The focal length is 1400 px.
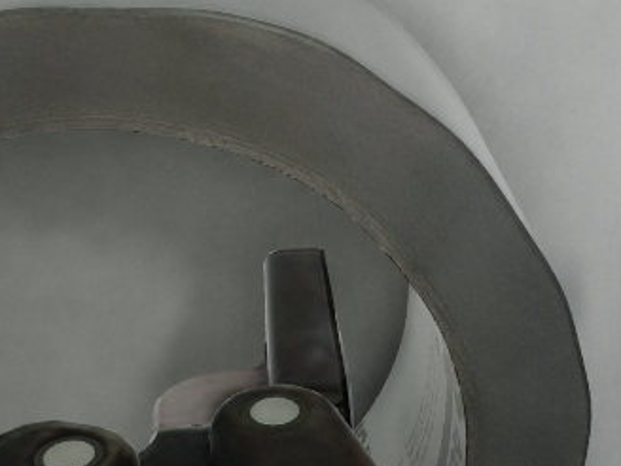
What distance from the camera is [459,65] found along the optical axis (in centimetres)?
18.6

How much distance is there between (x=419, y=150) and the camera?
137mm

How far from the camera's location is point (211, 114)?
0.444ft

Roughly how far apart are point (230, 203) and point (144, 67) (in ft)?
0.196

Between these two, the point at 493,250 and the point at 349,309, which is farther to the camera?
the point at 349,309

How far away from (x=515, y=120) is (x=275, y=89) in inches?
2.48

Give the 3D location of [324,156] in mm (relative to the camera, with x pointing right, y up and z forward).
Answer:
(1, 8, 137)

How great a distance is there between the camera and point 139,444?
8.03 inches

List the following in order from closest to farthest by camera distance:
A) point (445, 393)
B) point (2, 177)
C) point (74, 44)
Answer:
point (74, 44) < point (445, 393) < point (2, 177)

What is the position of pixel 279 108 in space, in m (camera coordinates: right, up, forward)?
(-0.003, 0.012, 0.135)

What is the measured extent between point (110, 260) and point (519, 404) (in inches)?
2.68

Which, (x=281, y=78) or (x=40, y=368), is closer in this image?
(x=281, y=78)

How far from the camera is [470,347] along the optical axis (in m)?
0.146

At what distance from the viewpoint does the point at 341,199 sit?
5.48 inches

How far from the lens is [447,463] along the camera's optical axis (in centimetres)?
16.1

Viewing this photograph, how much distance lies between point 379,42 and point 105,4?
34mm

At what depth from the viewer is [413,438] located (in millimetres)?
180

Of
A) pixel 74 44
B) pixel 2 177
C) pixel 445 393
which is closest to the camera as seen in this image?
pixel 74 44

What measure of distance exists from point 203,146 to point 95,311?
2.9 cm

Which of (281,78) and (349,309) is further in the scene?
(349,309)

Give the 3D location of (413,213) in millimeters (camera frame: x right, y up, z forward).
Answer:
(10, 2, 140)

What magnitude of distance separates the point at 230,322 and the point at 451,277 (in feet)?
0.200

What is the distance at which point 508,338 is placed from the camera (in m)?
0.146
